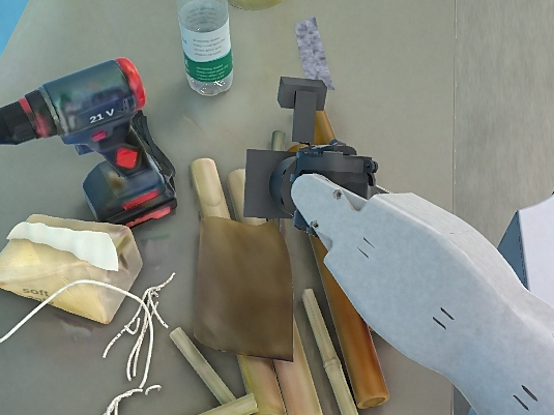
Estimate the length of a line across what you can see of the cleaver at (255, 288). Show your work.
Physical size ≈ 10.6 cm
Endpoints: (196, 287), (293, 290)
Apparent size = √((293 − 196)² + (290 − 287)²) = 97 px
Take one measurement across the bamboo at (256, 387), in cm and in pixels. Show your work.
Physical size ≈ 3.4 cm
Endpoints: (245, 390), (277, 382)
Apparent size = √((277 − 245)² + (390 − 382)²) = 33 px
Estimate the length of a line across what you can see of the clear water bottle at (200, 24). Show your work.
Physical size ≈ 5.9 cm
Endpoints: (180, 26), (228, 22)
Apparent size = √((228 − 180)² + (26 − 22)²) = 48 px
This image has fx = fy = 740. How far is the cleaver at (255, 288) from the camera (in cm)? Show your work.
Depth = focal length × physical size ÷ apparent size = 740 × 10.6 ÷ 97 = 80.9 cm
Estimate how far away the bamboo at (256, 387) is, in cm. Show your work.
Depth = focal length × physical size ÷ apparent size = 740 × 3.4 ÷ 33 = 76.2 cm
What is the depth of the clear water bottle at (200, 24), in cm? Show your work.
Depth = focal length × physical size ÷ apparent size = 740 × 5.9 ÷ 48 = 91.0 cm
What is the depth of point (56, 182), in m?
0.903
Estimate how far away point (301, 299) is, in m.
0.830
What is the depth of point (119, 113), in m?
0.730
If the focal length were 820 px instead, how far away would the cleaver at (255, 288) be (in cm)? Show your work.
Depth = focal length × physical size ÷ apparent size = 820 × 10.6 ÷ 97 = 89.6 cm
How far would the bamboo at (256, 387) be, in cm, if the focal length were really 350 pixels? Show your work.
Depth = focal length × physical size ÷ apparent size = 350 × 3.4 ÷ 33 = 36.1 cm
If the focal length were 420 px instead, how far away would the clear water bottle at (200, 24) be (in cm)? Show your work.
Depth = focal length × physical size ÷ apparent size = 420 × 5.9 ÷ 48 = 51.6 cm
